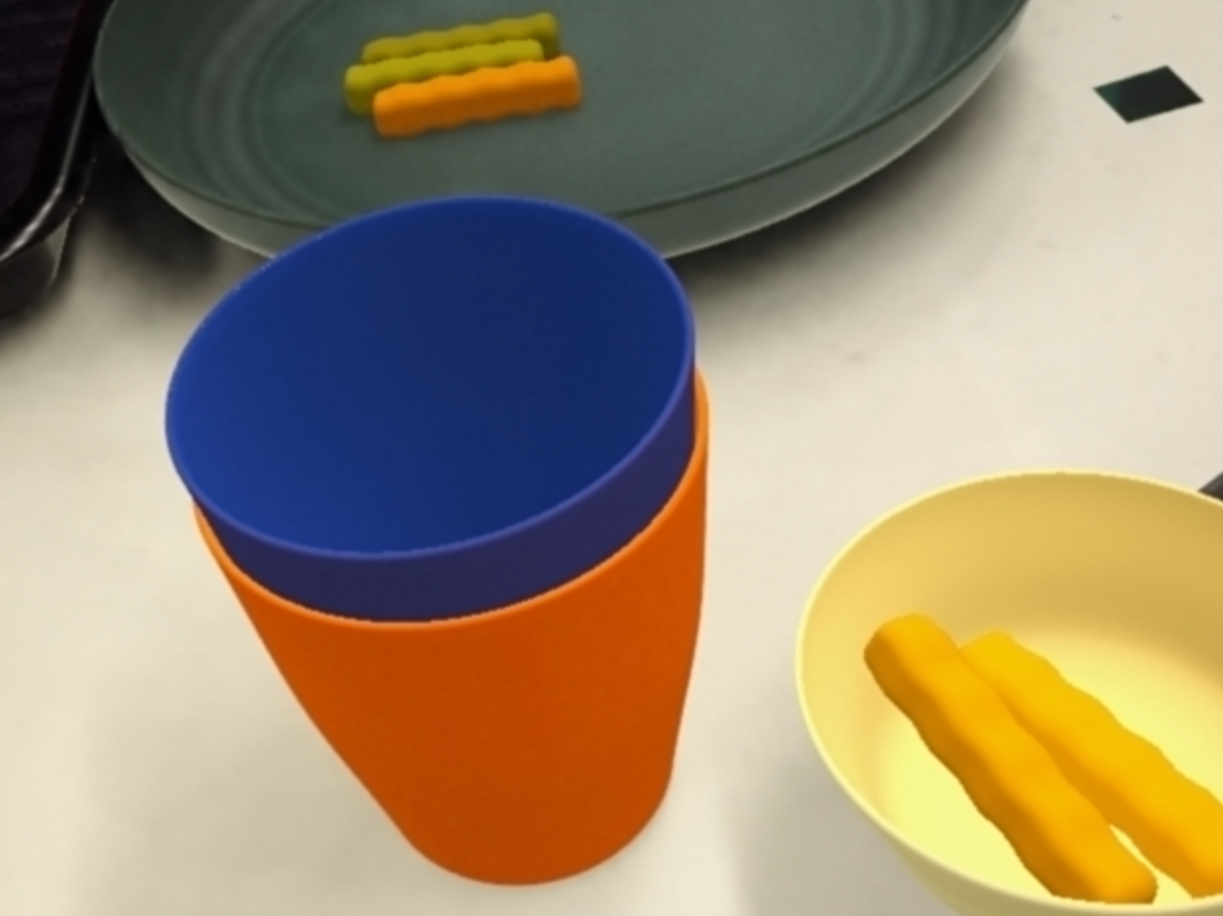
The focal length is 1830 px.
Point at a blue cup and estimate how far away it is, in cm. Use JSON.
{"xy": [330, 464], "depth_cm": 30.8}
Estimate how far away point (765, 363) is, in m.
0.391
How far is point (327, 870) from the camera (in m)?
0.310
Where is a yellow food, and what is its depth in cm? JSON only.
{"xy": [1076, 866], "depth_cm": 26.1}
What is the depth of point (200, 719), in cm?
34.3
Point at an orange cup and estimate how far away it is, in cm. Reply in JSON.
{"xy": [453, 752], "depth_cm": 26.3}
